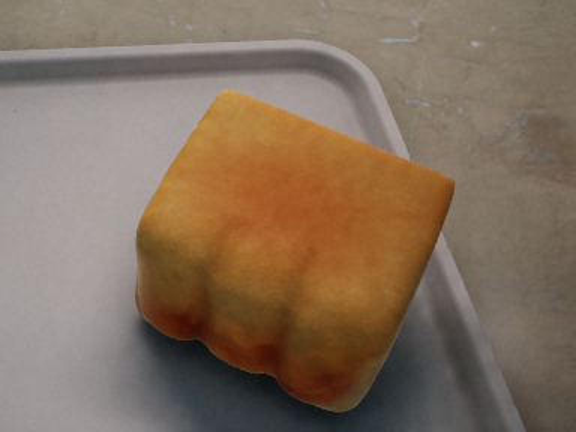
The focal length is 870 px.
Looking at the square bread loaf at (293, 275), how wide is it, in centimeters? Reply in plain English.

Width-wise, the square bread loaf at (293, 275) comes in at 8.4 centimetres.

